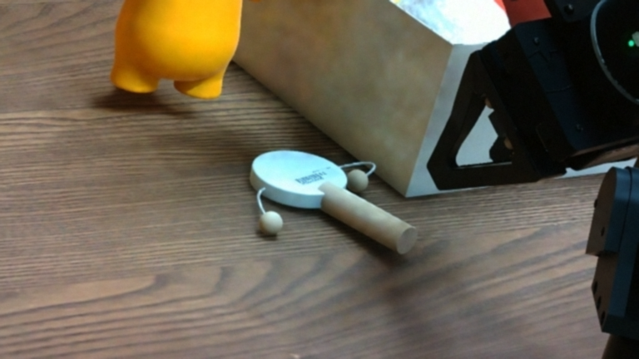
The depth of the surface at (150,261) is 1.19 m.
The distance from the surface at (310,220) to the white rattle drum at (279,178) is 0.03 m.
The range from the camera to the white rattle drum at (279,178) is 1.28 m.
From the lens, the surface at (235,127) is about 1.35 m away.
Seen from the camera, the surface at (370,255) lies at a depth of 1.25 m.
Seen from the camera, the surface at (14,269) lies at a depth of 1.15 m.
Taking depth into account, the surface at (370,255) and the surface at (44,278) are 0.19 m apart.
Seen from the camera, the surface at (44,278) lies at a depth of 1.15 m.
